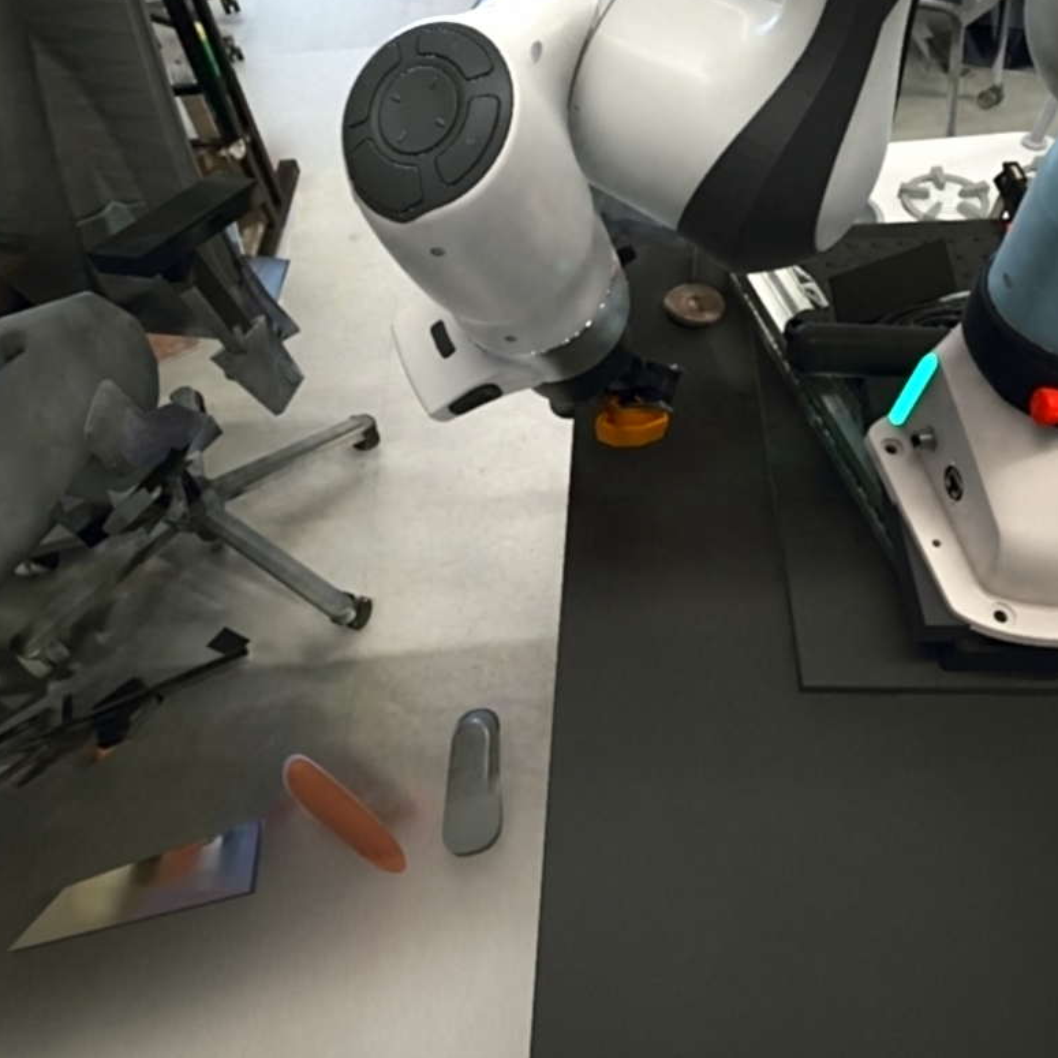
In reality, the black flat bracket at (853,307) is 4.6 cm wide.
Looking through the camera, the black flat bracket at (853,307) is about 69.0 cm away.
